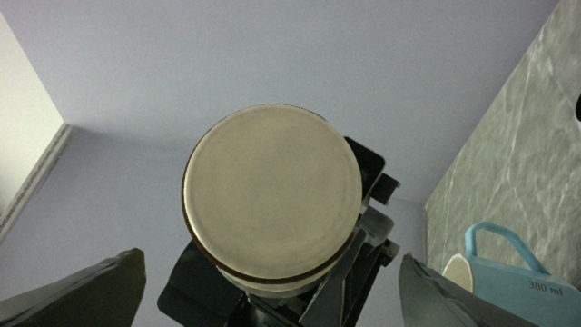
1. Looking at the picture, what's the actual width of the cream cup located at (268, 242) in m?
I'd estimate 0.066 m.
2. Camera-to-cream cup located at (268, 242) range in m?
The camera is 0.145 m from the cream cup located at (268, 242).
